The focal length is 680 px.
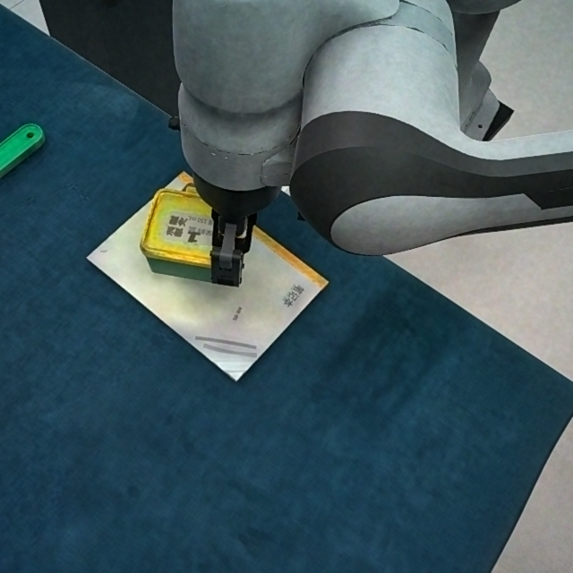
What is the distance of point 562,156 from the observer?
0.359 m

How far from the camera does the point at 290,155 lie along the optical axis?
0.477m

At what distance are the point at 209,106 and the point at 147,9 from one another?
64.7 centimetres

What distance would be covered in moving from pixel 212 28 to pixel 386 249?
0.156 m

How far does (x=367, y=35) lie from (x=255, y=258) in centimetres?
36.6

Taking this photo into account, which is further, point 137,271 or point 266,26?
point 137,271

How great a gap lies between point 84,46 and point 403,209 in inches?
31.46

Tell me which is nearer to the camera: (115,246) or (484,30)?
(484,30)

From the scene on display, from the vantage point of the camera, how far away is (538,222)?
398 mm

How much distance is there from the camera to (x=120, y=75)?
102.7cm

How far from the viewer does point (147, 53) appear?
1045mm

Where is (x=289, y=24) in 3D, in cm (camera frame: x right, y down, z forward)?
(0.2, -14.4, 37.1)

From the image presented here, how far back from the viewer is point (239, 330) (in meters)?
0.686

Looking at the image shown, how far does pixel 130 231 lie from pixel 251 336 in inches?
6.96

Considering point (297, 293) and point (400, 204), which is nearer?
point (400, 204)

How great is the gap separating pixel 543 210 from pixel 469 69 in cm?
30.1

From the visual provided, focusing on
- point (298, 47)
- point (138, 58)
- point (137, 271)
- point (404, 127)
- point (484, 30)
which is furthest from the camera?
point (138, 58)

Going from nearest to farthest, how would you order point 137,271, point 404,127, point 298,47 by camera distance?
point 404,127
point 298,47
point 137,271

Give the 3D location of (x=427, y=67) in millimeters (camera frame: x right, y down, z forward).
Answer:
(79, -123, 379)

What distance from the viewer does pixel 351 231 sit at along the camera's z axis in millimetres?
376

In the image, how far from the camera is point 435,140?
357 millimetres

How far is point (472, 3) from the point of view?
46.6 centimetres

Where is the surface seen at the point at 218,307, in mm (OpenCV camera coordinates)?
(-70, 22, 696)
